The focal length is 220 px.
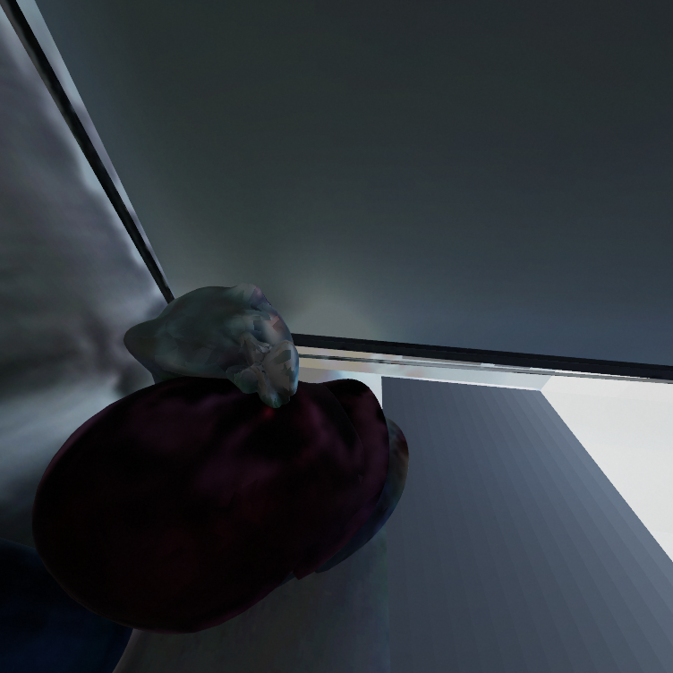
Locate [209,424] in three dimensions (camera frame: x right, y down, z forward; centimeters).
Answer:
(-7.0, 5.0, 12.3)

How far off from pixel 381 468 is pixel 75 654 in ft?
0.691

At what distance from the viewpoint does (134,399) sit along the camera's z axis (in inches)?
5.01

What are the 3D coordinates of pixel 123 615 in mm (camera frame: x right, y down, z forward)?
(-96, 126, 99)

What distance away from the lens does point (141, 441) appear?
106 mm

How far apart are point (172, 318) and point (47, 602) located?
0.166 metres

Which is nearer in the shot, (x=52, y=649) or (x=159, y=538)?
(x=159, y=538)

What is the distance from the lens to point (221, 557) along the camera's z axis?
0.343ft

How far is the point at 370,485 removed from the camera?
0.166 m

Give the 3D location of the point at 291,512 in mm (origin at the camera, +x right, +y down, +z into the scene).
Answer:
(-27, 104, 129)

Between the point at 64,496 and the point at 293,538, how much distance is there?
0.109 m

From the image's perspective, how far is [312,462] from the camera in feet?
0.490

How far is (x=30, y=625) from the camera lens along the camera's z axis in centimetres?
11.1

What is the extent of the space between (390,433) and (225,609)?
196mm

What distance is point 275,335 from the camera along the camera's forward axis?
184 mm

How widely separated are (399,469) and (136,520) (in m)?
0.210

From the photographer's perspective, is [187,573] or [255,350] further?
[255,350]

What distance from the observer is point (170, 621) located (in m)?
0.102

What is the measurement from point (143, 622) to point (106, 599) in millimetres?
25

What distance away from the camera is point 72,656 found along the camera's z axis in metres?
0.127

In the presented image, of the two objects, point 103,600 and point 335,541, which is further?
point 335,541
